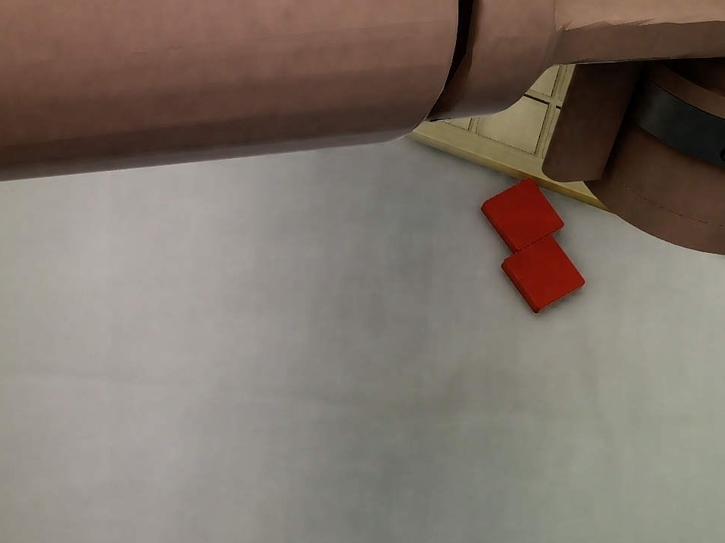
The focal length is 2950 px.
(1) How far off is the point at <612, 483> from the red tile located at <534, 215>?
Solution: 4.6in
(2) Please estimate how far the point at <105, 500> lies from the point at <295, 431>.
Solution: 3.2in
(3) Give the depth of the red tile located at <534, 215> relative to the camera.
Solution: 47.6in
